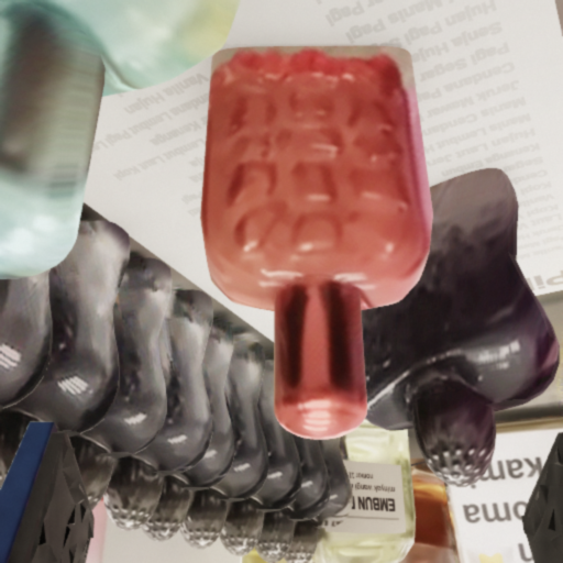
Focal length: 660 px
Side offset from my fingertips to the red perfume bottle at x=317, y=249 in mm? Right 4 millimetres.
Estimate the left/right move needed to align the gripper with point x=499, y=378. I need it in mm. Right 64 millimetres.
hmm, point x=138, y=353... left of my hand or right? Left.
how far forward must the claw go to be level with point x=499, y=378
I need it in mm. 78 millimetres.
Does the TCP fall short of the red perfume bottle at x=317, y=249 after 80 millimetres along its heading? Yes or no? No.
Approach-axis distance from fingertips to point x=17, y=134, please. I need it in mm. 10 millimetres.
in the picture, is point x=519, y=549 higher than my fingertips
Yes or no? No.
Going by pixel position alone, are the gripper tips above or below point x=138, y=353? Below.
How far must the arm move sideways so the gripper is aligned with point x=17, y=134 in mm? Left 37 millimetres.
